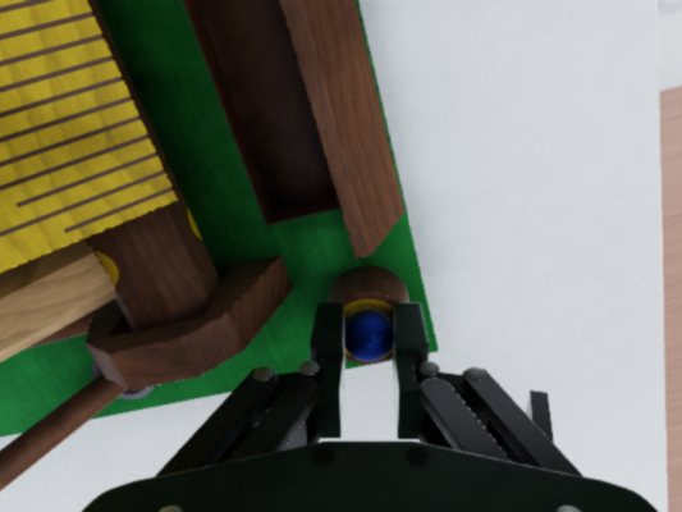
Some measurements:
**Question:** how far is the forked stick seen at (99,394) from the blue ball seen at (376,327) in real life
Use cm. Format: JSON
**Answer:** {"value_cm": 9.1}

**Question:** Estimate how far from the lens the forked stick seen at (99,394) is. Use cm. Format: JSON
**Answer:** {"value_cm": 16.1}

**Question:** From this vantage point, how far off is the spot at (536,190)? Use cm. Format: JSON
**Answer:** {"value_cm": 15.0}

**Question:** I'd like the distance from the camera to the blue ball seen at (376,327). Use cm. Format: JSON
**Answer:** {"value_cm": 13.1}

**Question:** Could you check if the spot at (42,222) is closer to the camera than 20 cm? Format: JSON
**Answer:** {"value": true}

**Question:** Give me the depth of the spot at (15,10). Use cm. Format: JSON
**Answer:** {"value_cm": 9.5}

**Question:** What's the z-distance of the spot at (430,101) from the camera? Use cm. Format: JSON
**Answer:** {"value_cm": 14.0}

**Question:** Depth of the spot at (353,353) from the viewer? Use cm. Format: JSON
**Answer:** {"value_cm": 13.4}

